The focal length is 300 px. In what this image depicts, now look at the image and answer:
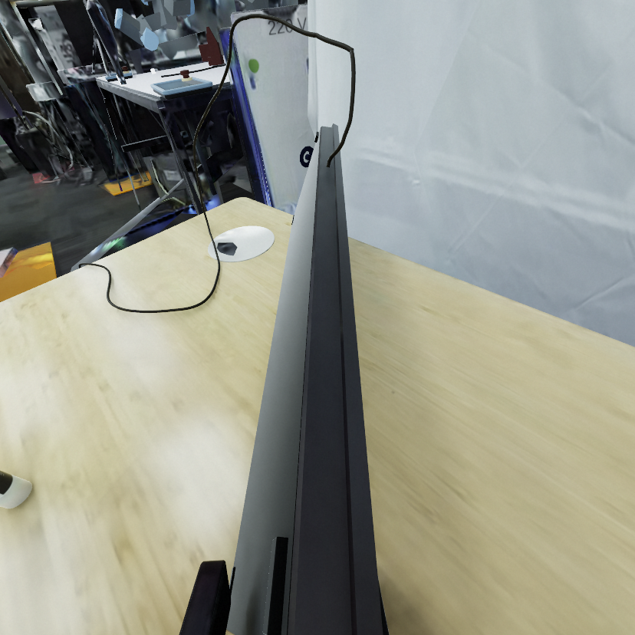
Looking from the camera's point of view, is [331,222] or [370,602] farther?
[331,222]

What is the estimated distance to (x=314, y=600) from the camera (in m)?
0.060

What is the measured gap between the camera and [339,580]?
0.063 m

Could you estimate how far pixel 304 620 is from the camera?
2.25 inches

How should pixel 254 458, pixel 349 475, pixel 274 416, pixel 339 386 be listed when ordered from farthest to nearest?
pixel 254 458, pixel 274 416, pixel 339 386, pixel 349 475

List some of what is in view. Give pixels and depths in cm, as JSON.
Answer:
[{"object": "black keyboard", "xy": [304, 582], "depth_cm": 6.2}, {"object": "keyboard cable", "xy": [337, 43], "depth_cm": 21.9}]

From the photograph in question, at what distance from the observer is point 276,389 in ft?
0.518

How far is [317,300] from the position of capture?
0.132 meters

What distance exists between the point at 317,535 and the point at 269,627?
2.0 cm

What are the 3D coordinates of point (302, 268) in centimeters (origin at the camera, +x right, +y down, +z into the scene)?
(-0.9, -2.9, 18.2)

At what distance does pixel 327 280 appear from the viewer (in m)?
0.144

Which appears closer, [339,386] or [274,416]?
[339,386]

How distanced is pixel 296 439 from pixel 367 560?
35 mm

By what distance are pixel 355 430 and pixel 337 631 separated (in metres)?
0.045

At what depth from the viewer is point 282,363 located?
0.161 metres

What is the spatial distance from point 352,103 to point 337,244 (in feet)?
0.386

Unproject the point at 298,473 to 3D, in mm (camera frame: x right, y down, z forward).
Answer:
(-5, 44, 79)

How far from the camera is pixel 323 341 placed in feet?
0.376
